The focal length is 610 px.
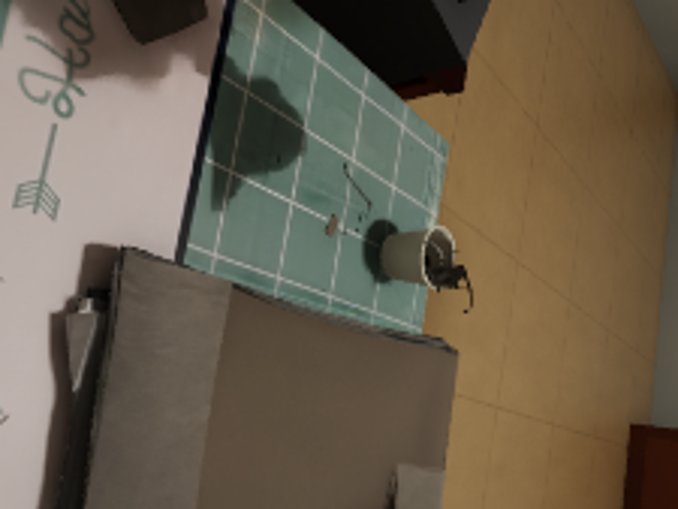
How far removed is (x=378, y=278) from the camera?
0.52 metres

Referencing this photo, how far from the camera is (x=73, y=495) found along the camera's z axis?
303mm

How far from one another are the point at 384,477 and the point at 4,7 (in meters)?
0.39

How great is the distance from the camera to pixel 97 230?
1.099ft

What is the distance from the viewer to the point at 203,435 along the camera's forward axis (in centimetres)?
34.6

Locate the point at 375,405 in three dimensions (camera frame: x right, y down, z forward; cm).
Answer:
(2.9, 12.3, 46.6)

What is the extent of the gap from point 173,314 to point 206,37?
0.18 meters

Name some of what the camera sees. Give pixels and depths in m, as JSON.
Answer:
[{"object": "cup", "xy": [402, 257], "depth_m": 0.501}, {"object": "stacked grey sheets", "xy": [200, 420], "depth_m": 0.345}]

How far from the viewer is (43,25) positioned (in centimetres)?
32.4

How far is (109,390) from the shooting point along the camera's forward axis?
0.31 meters

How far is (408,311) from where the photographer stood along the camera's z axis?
0.55 m

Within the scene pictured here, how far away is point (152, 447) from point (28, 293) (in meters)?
0.10

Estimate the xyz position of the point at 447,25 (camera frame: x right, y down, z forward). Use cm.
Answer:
(10.5, -21.2, 61.8)

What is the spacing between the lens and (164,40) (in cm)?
37.6
